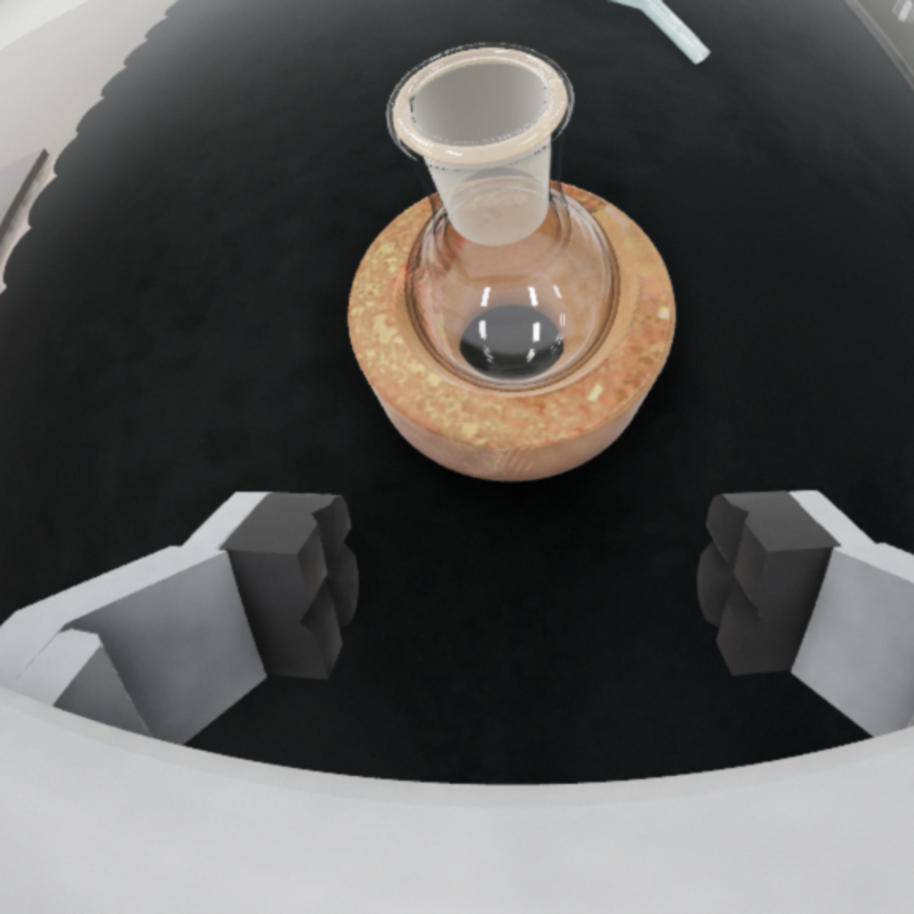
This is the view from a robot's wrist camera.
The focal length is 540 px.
how much the gripper must go left-right, up-down and front-back for touching the round bottom flask at x=513, y=305 (cm)? Use a full sentence.
To touch the round bottom flask at x=513, y=305, the robot must shift its gripper 0.2 cm left, 2.6 cm up and 4.0 cm forward.
how much the gripper must go left-right, up-down and front-back for touching the funnel at x=676, y=29 (cm)? Use a full sentence.
To touch the funnel at x=676, y=29, the robot must shift its gripper 7.5 cm right, 15.3 cm up and 18.8 cm forward.
how much the gripper must go left-right, up-down and front-back for touching the surface at x=864, y=121 (cm)? Use a full sentence.
To touch the surface at x=864, y=121, the robot must shift its gripper 17.7 cm right, 12.3 cm up and 18.4 cm forward.
